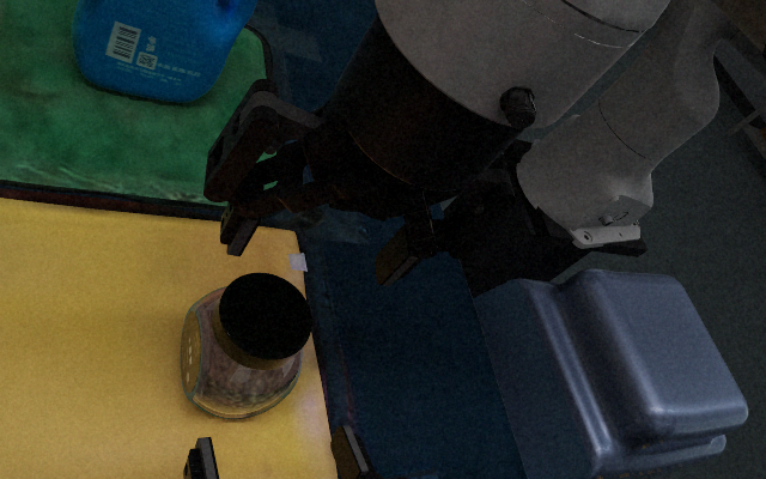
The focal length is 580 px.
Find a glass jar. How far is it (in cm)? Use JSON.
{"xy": [210, 387], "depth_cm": 38.4}
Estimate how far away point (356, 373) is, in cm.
52.0
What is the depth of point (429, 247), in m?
0.319
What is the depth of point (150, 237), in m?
0.490
